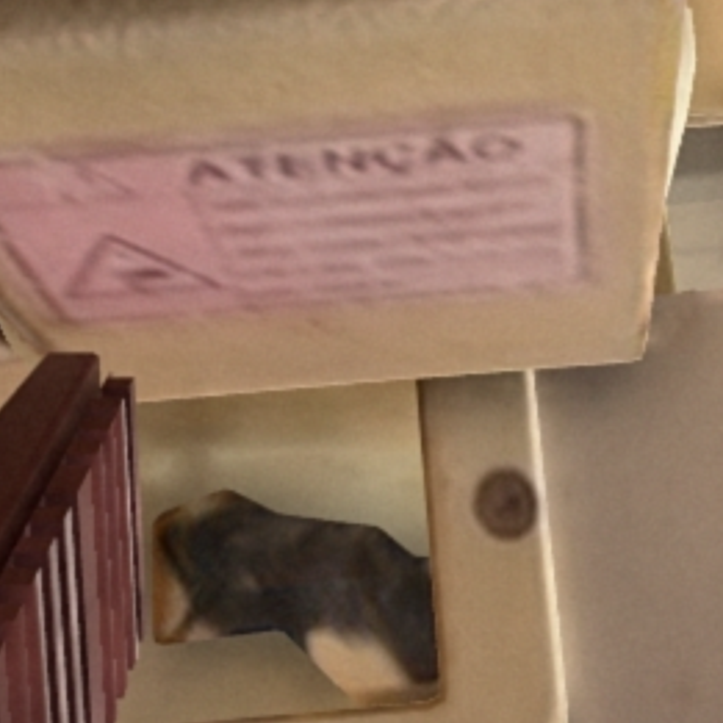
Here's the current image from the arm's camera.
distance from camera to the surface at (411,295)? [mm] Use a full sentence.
Looking through the camera, the surface at (411,295) is about 195 mm away.

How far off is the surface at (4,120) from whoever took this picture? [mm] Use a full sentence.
Relative to the camera, the surface at (4,120) sits at a depth of 153 mm.

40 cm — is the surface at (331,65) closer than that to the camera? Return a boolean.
True

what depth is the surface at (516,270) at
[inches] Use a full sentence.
The surface at (516,270) is at a depth of 7.5 in.

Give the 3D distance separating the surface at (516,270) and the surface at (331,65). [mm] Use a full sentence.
The vector from the surface at (516,270) to the surface at (331,65) has a length of 51 mm.

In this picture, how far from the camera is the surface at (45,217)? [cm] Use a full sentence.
The surface at (45,217) lies at roughly 17.2 cm from the camera.

